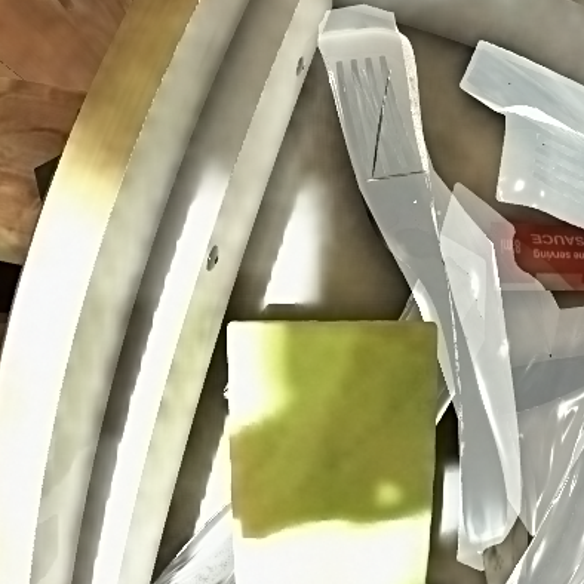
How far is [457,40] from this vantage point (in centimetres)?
18.5

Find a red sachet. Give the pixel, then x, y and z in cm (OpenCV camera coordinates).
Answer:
(552,249), at (10.0, -1.7, 17.0)

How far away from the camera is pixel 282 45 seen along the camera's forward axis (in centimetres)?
13.8

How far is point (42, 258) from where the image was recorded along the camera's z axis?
0.348 feet

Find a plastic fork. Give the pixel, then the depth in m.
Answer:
[454, 285], 0.154 m

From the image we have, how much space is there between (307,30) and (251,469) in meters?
0.156

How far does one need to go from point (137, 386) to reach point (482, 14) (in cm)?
18.2

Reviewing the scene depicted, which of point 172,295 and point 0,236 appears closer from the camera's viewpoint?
point 172,295

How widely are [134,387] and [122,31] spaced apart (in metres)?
0.097

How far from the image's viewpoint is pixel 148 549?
166mm

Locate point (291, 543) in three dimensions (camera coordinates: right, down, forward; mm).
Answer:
(-1, 85, 152)

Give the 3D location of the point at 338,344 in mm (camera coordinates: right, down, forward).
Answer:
(15, 17, 154)

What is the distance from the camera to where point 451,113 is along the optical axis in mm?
184

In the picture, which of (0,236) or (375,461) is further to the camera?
(0,236)

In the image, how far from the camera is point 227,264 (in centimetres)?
16.6

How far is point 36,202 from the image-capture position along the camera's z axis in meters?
0.956

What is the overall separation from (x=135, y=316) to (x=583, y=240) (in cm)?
16.8

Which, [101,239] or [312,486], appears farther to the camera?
[312,486]

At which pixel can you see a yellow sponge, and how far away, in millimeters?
(334,532), 151 millimeters

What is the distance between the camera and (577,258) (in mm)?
170
